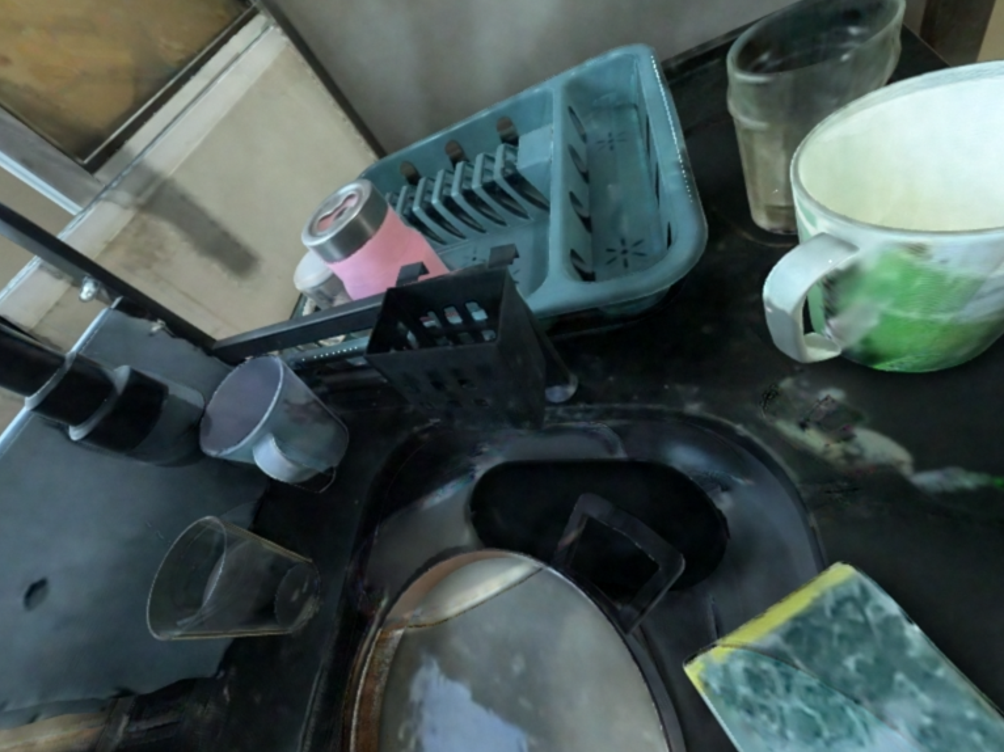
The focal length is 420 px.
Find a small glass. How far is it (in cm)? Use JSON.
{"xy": [283, 590], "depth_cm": 28.5}
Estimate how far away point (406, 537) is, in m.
0.38
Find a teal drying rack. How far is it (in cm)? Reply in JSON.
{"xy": [642, 274], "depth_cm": 25.5}
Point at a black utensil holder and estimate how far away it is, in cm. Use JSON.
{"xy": [486, 393], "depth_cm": 22.2}
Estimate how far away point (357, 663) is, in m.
0.31
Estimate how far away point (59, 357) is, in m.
0.23
